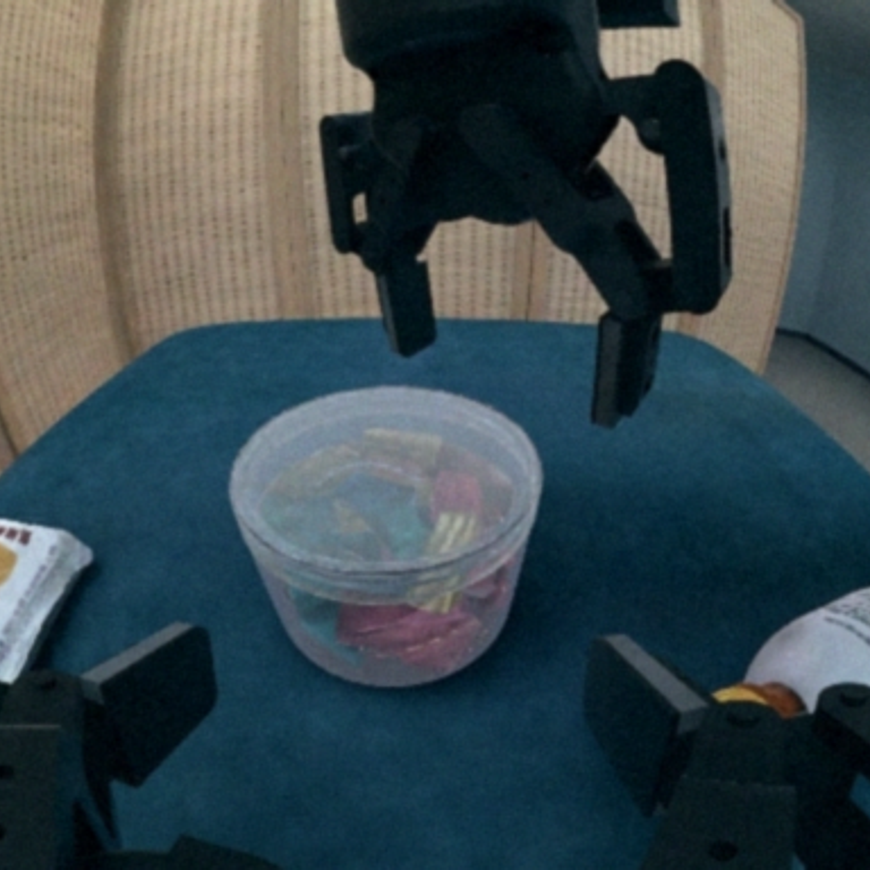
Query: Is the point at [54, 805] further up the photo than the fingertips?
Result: no
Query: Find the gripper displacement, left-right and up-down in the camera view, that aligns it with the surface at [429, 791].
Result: right: 0.7 centimeters, then down: 5.3 centimeters
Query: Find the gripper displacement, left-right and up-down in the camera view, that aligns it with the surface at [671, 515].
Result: right: 13.7 centimeters, then up: 2.0 centimeters
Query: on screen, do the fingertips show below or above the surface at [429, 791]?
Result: above
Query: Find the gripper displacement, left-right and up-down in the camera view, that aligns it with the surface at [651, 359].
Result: right: 7.1 centimeters, then up: 7.7 centimeters
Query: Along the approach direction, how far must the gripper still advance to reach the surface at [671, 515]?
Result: 11.9 centimeters
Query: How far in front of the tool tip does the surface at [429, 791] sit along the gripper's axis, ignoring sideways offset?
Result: 1.6 centimeters
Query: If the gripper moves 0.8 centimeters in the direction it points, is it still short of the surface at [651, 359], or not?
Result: yes
